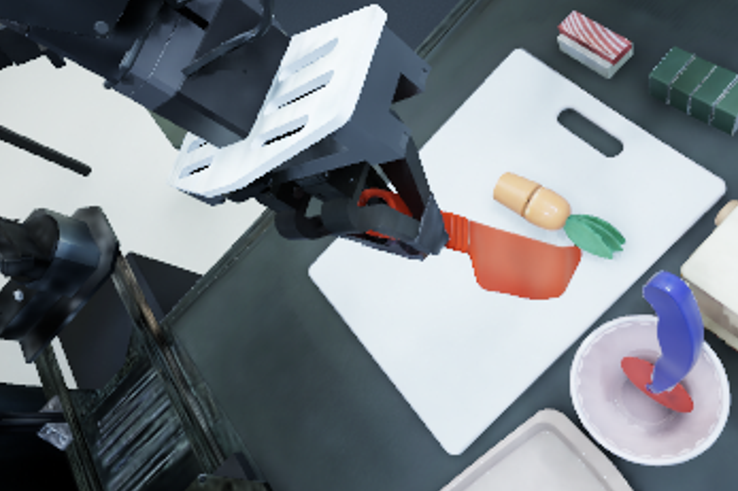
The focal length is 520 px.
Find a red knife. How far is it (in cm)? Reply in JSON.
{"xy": [492, 264], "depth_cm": 30.4}
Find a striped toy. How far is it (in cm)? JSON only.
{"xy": [605, 39], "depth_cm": 53.1}
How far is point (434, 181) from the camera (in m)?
0.595
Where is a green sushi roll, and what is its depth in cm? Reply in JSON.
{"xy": [705, 109], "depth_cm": 47.9}
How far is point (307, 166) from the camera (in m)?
0.188
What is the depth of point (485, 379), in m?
0.506
